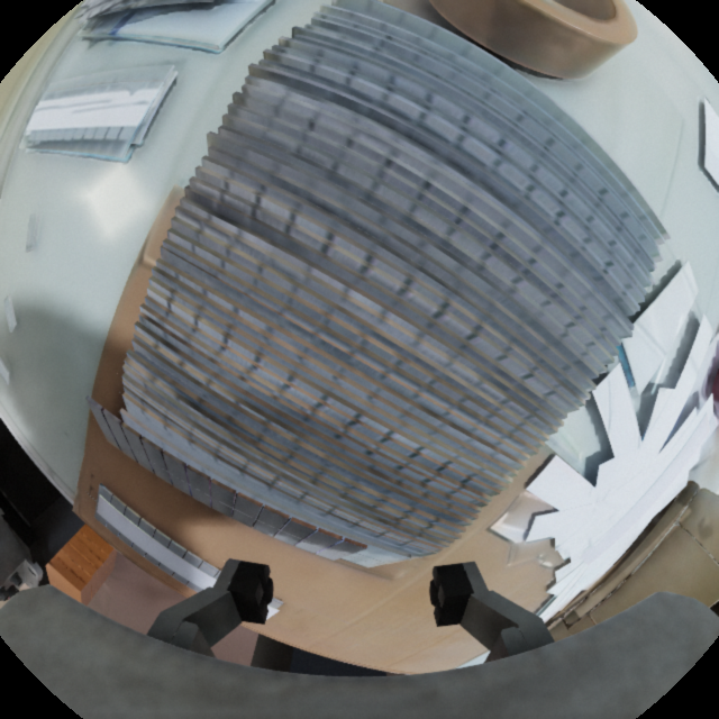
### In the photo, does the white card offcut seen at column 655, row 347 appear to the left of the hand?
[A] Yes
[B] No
[B]

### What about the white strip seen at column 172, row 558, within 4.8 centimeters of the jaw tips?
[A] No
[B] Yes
[A]

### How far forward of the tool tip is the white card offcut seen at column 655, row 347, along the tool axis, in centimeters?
2.6 centimeters

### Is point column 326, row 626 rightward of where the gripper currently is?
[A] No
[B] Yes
[A]

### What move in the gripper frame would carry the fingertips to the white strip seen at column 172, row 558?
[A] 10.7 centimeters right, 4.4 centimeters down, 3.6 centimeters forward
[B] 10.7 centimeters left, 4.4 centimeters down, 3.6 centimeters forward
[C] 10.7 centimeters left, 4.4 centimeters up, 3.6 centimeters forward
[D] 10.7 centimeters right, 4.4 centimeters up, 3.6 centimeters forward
[B]

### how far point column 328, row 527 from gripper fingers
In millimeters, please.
21 millimeters

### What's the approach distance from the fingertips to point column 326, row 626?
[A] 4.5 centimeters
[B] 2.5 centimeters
[A]

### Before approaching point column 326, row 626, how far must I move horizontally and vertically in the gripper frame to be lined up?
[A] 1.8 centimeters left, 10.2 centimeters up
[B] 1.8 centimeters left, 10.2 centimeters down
[B]

